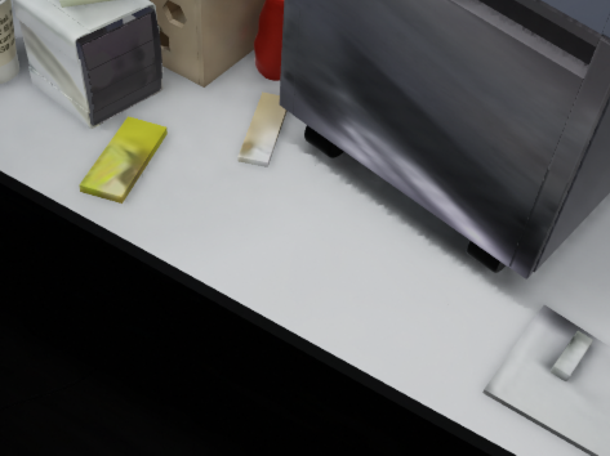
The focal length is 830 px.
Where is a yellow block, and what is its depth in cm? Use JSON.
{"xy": [124, 174], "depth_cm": 97.8}
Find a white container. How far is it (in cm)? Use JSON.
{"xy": [127, 58], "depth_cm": 100.0}
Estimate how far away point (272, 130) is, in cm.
107.0
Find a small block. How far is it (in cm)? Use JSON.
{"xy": [565, 360], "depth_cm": 89.1}
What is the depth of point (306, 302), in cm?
91.6
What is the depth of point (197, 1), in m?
1.017
